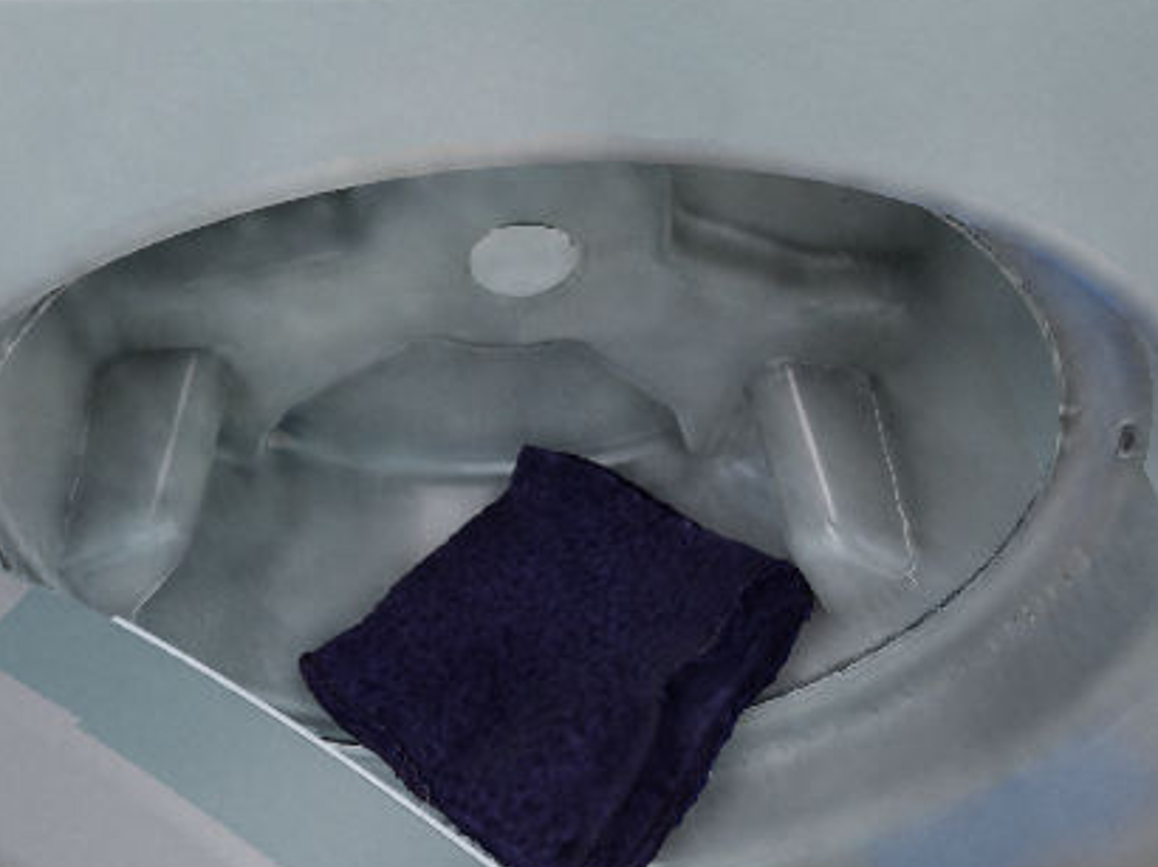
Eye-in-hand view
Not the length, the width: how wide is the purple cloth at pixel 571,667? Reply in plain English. Around 96 mm across.
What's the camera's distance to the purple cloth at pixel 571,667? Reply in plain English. It's 407 mm away.
